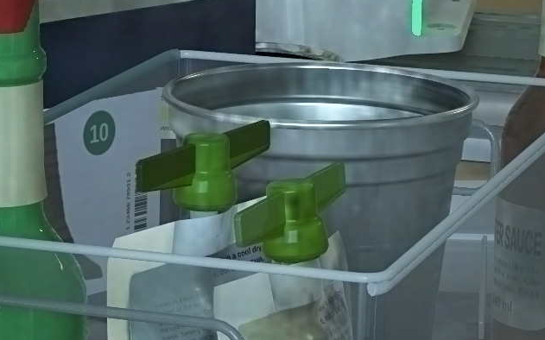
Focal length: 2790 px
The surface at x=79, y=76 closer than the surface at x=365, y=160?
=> No.
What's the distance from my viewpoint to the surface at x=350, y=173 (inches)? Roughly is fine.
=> 33in.
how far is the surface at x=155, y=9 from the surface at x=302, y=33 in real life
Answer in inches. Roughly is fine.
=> 17in.
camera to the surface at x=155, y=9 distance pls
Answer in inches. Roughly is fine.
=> 42in.
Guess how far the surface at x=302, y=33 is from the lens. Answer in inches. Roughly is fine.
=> 59in.
